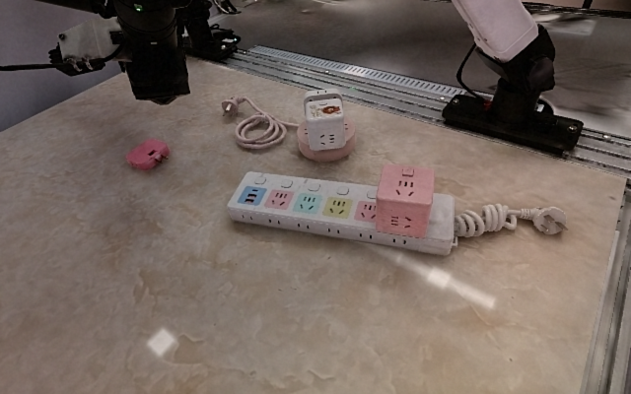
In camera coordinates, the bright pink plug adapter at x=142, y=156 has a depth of 60.0 centimeters.
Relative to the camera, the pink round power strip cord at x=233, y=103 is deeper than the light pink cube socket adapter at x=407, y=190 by 29.9 centimeters.
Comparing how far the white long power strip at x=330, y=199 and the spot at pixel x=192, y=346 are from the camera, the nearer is the spot at pixel x=192, y=346.
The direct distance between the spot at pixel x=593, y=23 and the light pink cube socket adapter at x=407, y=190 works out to 79.5 centimeters.
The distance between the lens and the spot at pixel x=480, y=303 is 36.3 centimeters.
